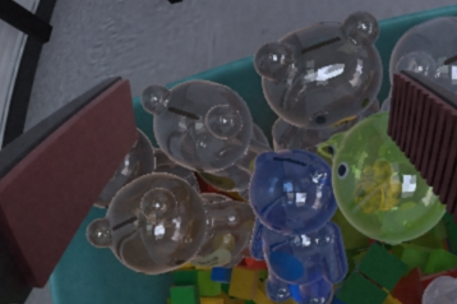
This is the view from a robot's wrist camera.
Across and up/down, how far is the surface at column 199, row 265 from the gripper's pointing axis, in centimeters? 5.2 centimeters to the left; 18.7 centimeters down
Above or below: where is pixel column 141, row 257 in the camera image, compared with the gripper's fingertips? below
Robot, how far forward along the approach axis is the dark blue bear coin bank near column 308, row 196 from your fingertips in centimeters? 7.5 centimeters
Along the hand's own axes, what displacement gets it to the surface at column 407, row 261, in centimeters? 15.7 centimeters to the right; 21.0 centimeters down; 13.1 centimeters forward
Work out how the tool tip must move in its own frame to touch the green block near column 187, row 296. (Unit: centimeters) 7.9 centimeters to the left; 27.1 centimeters down; 14.3 centimeters forward
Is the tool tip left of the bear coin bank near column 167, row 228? no
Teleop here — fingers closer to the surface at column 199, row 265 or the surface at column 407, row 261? the surface at column 199, row 265
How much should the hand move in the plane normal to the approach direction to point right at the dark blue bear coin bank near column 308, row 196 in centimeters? 3.3 centimeters to the right; 9.1 centimeters down
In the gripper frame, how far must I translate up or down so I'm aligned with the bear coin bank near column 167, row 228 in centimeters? 10.6 centimeters down
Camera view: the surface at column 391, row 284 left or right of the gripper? right
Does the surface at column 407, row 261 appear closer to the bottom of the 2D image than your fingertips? yes
